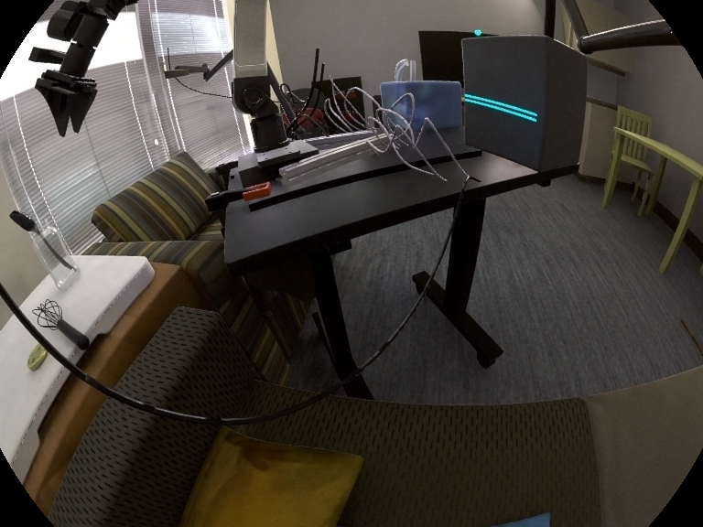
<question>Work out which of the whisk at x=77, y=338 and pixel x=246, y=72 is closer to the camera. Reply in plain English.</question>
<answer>I'd say the whisk at x=77, y=338.</answer>
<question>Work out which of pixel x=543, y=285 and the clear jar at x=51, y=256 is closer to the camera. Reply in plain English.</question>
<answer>It looks like the clear jar at x=51, y=256 is nearer.</answer>
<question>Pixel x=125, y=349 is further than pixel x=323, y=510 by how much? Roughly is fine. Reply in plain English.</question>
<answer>About 12 centimetres further away.</answer>
